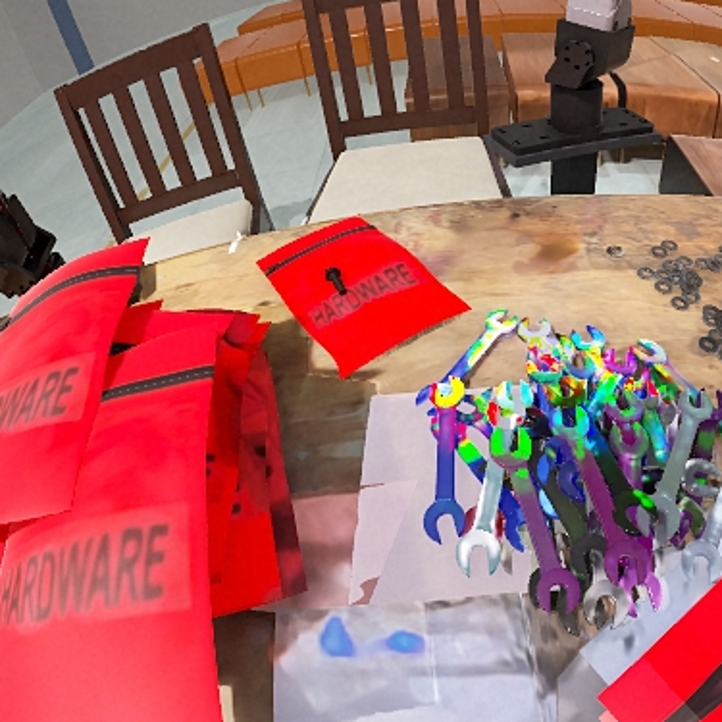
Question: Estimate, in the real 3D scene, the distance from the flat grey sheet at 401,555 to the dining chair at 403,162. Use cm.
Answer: 106.5 cm.

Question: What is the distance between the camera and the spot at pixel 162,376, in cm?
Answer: 25.3 cm.

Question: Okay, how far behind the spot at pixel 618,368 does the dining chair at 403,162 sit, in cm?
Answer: 86.0 cm.

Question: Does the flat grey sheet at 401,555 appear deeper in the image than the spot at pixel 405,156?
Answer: No.

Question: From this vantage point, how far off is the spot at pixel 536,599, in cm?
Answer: 25.7 cm.

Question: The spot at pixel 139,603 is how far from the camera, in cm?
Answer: 17.0 cm.

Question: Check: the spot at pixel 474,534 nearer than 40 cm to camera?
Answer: Yes.

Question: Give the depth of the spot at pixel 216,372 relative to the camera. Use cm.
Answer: 36.5 cm.

